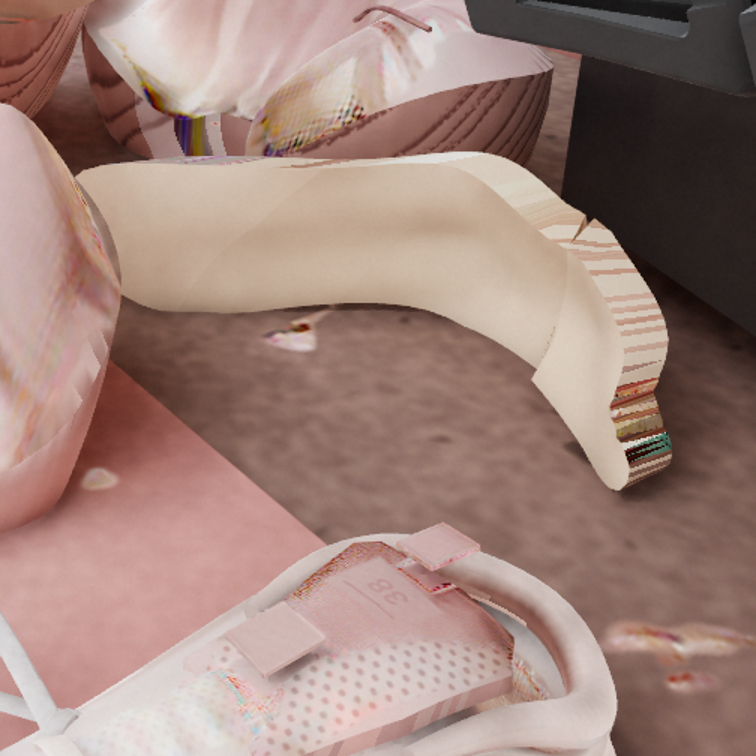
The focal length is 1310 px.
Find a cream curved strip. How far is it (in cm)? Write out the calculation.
Location: (333, 222)
Endpoints: (142, 160), (663, 364)
Apparent size = √((663 - 142)² + (364 - 160)²) = 560 px
Actual size ≈ 25.3 cm
Distance from the camera = focal length · actual size / apparent size = 1310 · 25.3 / 560 = 59.2 cm
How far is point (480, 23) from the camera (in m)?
0.33
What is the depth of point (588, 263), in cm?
56.2
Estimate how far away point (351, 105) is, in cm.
63.2
